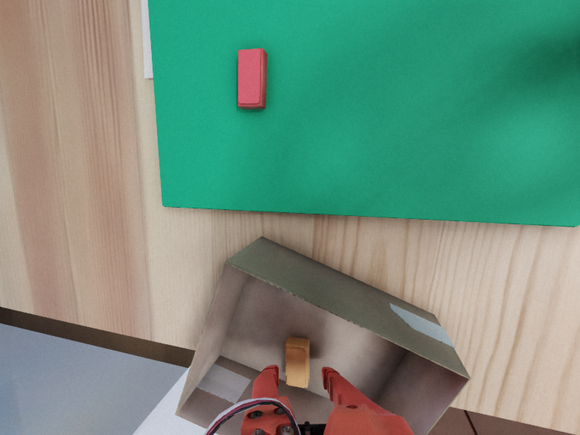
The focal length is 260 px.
Please give distance of the red toy brick near (248,66) from the beige toy brick near (300,370).
[A] 20.0 centimeters [B] 34.4 centimeters
A
How far back is point (162,359) relative to point (94,256), as seen by the camera?
[A] 98.1 centimeters [B] 167.4 centimeters
A
Work out how far point (94,256) is from point (112,93).
[A] 26.0 centimeters [B] 13.8 centimeters [C] 49.0 centimeters
B
Give me the depth of the beige toy brick near (300,370).
[A] 18.3 centimeters [B] 29.9 centimeters [C] 11.2 centimeters [D] 49.0 centimeters
A
How far is the red toy brick near (248,66) from me, looking through this camera?
[A] 15.3 centimeters [B] 7.0 centimeters
A
